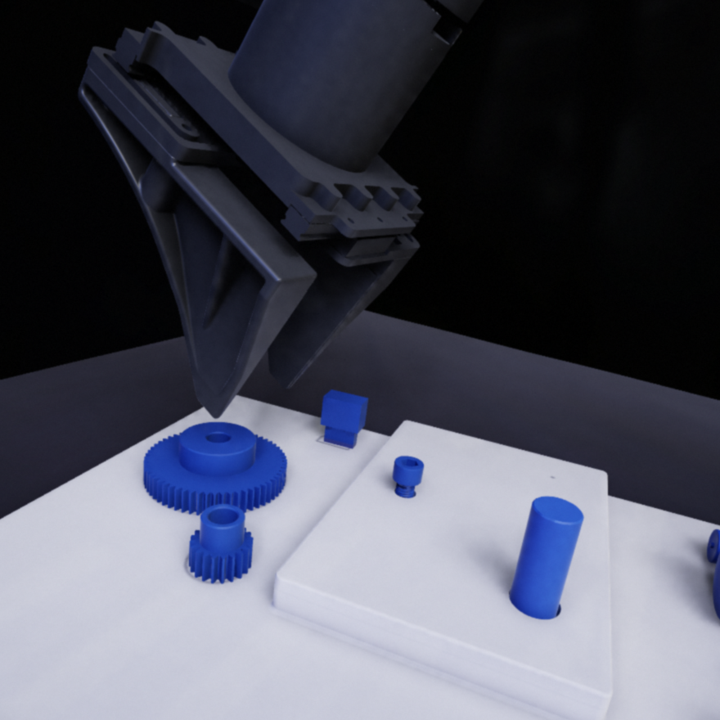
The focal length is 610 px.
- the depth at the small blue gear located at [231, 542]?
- about 8.2 in
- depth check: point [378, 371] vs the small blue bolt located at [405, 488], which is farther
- point [378, 371]
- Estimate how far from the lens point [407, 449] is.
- about 11.6 in
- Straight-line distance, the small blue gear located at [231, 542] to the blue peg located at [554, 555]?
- about 4.2 in
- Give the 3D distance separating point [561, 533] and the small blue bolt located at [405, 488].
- about 3.2 in
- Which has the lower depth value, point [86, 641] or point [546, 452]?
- point [86, 641]
